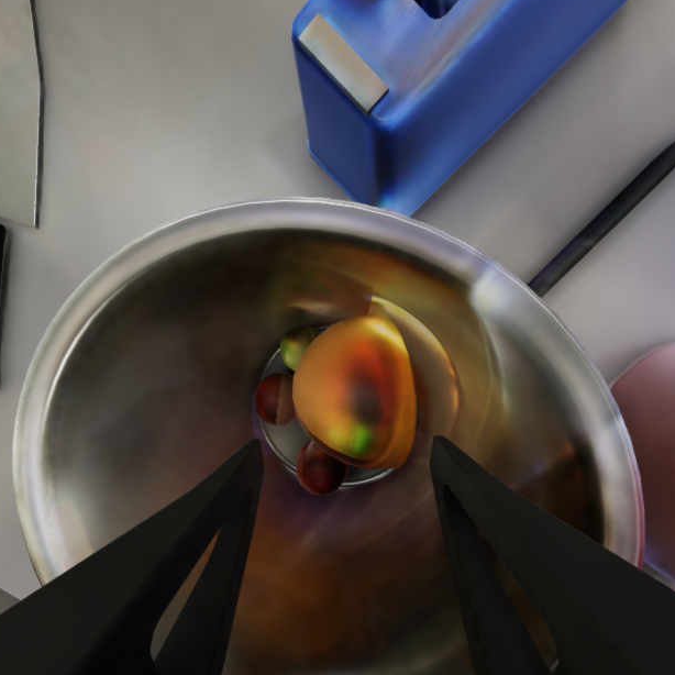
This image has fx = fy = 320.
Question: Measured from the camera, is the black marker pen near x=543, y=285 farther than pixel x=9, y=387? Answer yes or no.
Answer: No

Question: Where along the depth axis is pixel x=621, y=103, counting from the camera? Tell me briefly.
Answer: The distance between the lens and pixel x=621, y=103 is 15.5cm.

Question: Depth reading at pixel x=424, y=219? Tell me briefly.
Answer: In this image, the depth of pixel x=424, y=219 is roughly 17.3cm.

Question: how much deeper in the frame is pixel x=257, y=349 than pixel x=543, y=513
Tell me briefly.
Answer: The front-to-back separation from pixel x=543, y=513 back to pixel x=257, y=349 is 11.7cm.

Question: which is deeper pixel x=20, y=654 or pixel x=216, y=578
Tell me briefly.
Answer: Measured from the camera, the farther of pixel x=20, y=654 and pixel x=216, y=578 is pixel x=216, y=578.

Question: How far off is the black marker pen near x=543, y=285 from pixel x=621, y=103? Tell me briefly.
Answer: The estimated distance from the black marker pen near x=543, y=285 to pixel x=621, y=103 is 9.1cm.

